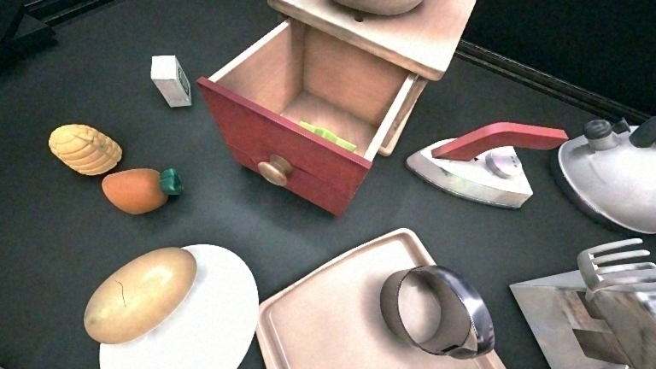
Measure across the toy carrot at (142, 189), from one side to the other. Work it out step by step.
Real span ~ 3.4 cm
Edges: (139, 169), (147, 211)
Span in pixels = sqrt((147 - 139)**2 + (211 - 169)**2) = 43 px
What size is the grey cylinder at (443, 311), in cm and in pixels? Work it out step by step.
Real span ~ 7.4 cm
Edges: (380, 299), (491, 320)
Span in pixels = sqrt((491 - 380)**2 + (320 - 299)**2) = 113 px
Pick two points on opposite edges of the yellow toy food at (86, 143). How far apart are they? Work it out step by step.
Real span ~ 3.8 cm
Edges: (72, 168), (95, 129)
Span in pixels = sqrt((95 - 72)**2 + (168 - 129)**2) = 45 px
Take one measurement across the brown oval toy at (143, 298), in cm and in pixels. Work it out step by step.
Real span ~ 4.2 cm
Edges: (120, 268), (161, 322)
Span in pixels = sqrt((161 - 120)**2 + (322 - 268)**2) = 68 px
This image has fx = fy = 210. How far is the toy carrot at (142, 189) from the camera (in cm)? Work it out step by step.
Depth = focal length * real span / span in pixels = 210 * 3.4 / 43 = 16.6 cm
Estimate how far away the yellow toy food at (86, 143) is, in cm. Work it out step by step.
Depth = focal length * real span / span in pixels = 210 * 3.8 / 45 = 17.7 cm
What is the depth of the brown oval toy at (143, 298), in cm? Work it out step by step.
Depth = focal length * real span / span in pixels = 210 * 4.2 / 68 = 13.0 cm
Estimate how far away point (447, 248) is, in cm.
20.7
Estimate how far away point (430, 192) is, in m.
0.233
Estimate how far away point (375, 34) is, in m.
0.158
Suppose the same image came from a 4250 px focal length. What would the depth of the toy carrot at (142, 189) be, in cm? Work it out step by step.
Depth = focal length * real span / span in pixels = 4250 * 3.4 / 43 = 336.0 cm
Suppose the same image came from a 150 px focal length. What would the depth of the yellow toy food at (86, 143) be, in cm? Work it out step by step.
Depth = focal length * real span / span in pixels = 150 * 3.8 / 45 = 12.7 cm
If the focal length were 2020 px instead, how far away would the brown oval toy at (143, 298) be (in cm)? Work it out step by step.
Depth = focal length * real span / span in pixels = 2020 * 4.2 / 68 = 124.8 cm
